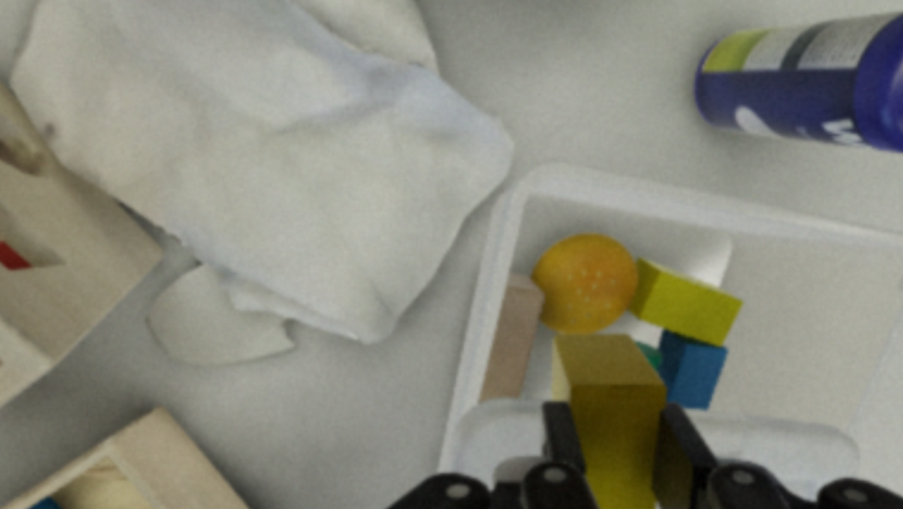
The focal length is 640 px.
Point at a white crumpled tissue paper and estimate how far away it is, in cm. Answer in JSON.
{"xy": [335, 132], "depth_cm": 27.8}
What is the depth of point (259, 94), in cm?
25.8
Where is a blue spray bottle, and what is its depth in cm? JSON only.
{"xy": [794, 72], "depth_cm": 27.0}
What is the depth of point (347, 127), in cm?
27.6
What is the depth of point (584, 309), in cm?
35.7
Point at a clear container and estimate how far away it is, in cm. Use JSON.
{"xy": [834, 283], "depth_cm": 32.8}
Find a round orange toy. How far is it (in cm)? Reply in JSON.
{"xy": [574, 297], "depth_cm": 35.3}
